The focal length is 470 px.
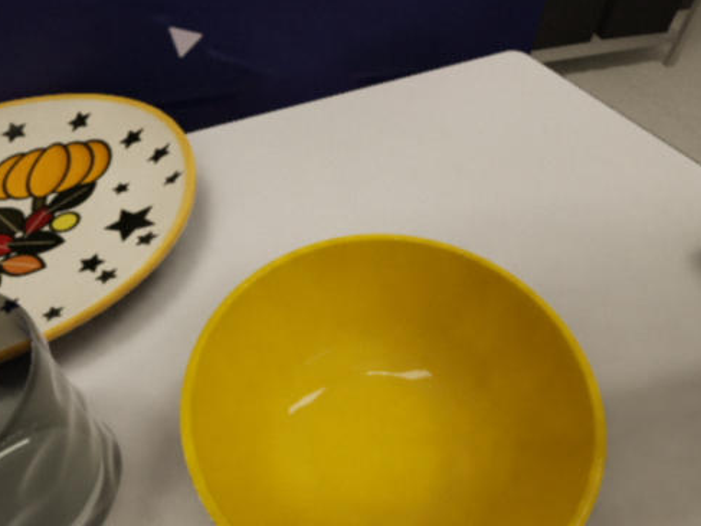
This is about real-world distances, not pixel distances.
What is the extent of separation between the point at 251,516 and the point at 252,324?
6.4 centimetres

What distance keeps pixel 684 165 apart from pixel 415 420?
0.769 feet

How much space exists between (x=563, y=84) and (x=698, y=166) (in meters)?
0.111

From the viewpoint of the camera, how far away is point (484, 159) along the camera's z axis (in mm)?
298

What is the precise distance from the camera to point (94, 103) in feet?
1.006

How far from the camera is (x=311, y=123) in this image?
1.085 ft

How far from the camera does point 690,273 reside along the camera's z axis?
234mm

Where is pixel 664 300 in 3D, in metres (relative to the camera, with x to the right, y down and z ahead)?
(0.141, 0.018, 0.223)

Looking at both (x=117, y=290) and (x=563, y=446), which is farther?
(x=117, y=290)

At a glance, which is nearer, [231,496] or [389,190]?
[231,496]

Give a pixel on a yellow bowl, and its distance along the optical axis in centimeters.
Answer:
(393, 411), 17.8 centimeters

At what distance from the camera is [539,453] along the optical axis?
5.66 inches

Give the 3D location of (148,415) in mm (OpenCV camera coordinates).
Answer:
(-83, 63, 182)

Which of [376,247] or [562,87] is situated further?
[562,87]

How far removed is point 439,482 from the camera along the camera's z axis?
15.9 cm

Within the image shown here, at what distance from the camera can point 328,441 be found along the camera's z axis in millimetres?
169

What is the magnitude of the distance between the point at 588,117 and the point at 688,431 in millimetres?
218

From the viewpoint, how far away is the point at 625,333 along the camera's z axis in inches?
8.28
